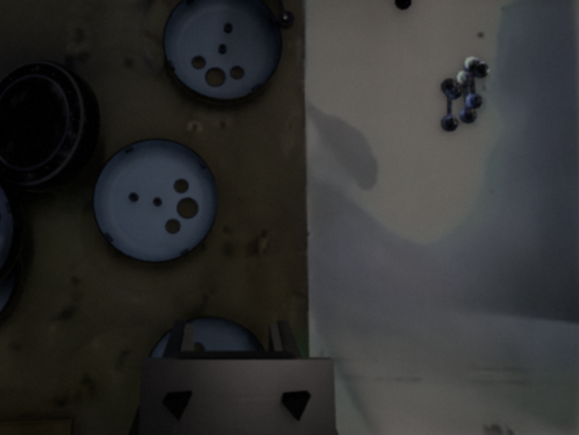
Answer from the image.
The displacement from the fingertips to pixel (151, 184) in the end-effector frame is four centimetres left, five centimetres up and eight centimetres forward.
The displacement from the fingertips to pixel (14, 222) in the end-effector frame is ten centimetres left, four centimetres up and four centimetres forward.
